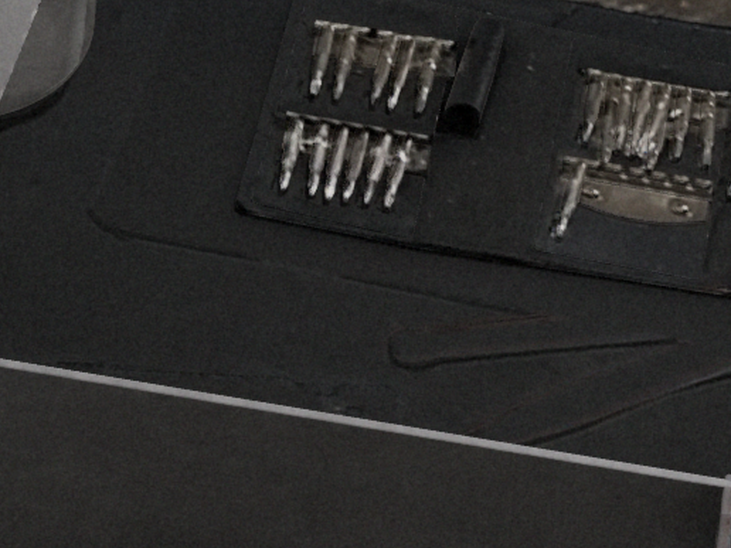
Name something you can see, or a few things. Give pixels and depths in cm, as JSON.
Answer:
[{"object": "black screwdriver bit case", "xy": [401, 92], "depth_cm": 95.8}]

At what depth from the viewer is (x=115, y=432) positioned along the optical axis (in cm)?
73.3

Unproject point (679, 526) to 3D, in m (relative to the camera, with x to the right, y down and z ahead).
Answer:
(0.066, 0.053, 0.721)

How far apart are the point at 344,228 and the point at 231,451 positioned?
0.192 meters

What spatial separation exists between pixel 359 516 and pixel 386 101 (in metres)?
0.241

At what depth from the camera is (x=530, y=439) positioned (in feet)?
2.822

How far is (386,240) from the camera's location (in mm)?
912

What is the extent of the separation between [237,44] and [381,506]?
272 millimetres

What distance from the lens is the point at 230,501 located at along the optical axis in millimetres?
740

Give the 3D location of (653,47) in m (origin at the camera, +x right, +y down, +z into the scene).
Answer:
(0.083, -0.066, 0.987)

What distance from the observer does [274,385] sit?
34.22 inches

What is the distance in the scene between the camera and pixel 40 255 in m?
0.902

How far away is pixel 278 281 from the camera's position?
0.900m

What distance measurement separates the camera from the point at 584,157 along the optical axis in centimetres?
94.1
